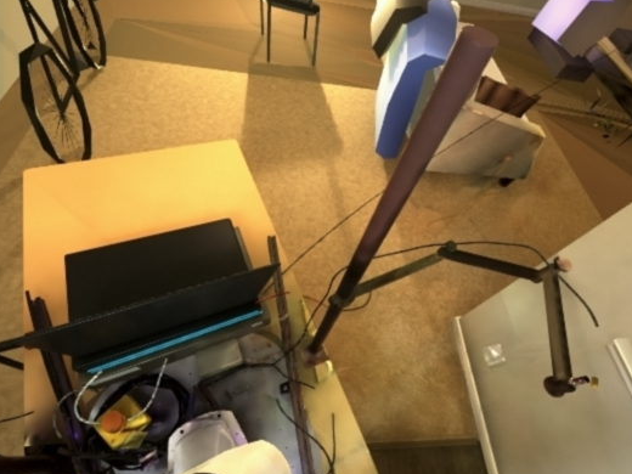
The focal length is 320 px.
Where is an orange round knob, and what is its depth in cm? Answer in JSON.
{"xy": [109, 429], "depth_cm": 63.3}
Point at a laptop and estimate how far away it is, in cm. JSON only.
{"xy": [111, 287], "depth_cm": 75.8}
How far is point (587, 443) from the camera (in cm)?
103.9
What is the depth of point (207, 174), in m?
1.160
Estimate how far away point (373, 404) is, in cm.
155.8
